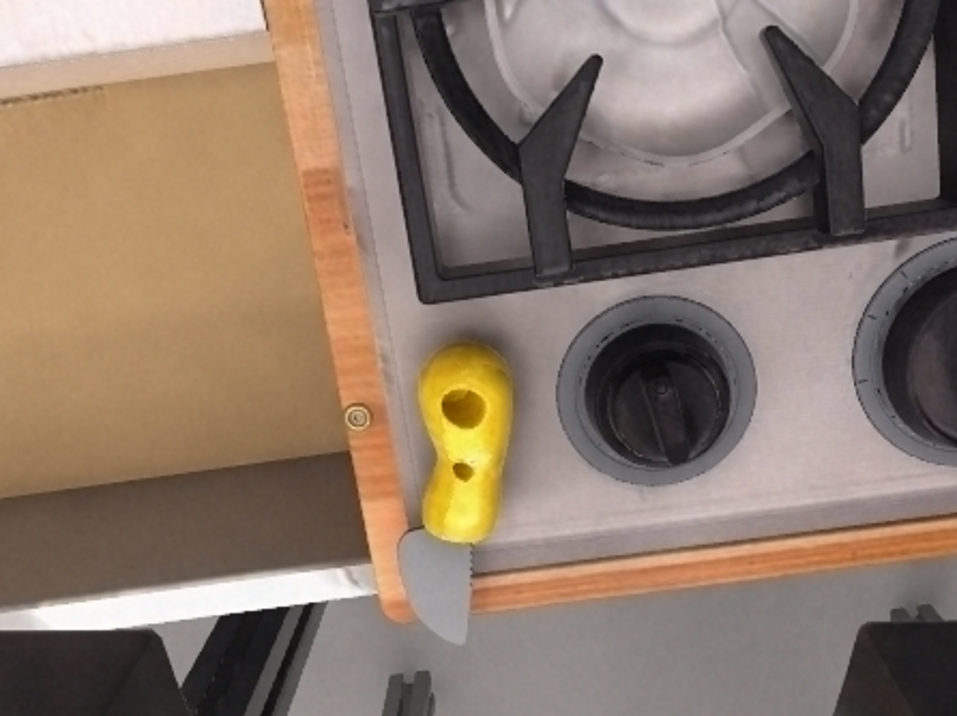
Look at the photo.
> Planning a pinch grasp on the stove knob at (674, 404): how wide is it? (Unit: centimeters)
3.6
